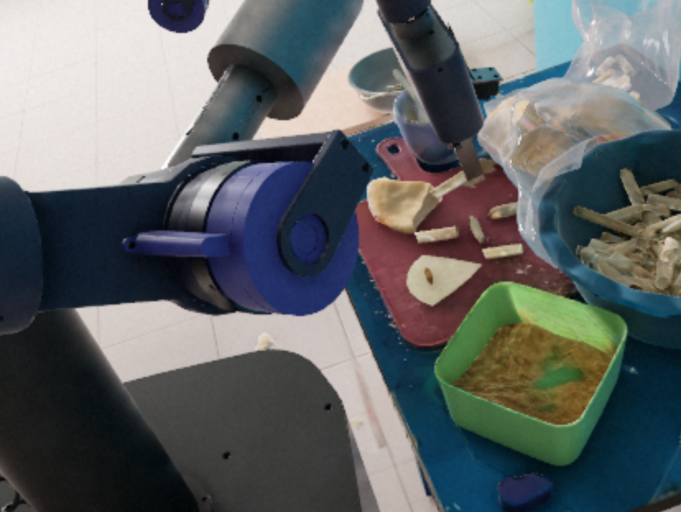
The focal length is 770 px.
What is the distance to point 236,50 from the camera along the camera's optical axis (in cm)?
47.9

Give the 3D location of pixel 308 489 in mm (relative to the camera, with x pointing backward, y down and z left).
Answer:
(-1041, 315, 43)

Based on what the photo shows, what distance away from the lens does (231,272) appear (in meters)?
0.353

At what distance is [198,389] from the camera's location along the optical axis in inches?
47.91

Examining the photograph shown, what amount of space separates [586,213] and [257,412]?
0.637 meters

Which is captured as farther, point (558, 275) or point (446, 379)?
point (558, 275)

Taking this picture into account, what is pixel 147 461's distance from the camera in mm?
900

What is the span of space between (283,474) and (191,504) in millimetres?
131

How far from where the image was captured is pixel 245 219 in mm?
341

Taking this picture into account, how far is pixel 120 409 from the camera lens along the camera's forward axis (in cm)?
85.1

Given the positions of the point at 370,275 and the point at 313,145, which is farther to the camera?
the point at 370,275

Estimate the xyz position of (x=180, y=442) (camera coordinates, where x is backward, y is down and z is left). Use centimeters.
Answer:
(-114.7, 27.7, 23.9)

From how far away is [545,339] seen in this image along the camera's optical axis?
678 millimetres

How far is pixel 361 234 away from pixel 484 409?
0.307 metres

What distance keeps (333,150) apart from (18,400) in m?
0.510

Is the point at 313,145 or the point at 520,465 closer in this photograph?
the point at 313,145

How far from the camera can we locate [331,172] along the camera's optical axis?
37.1 centimetres
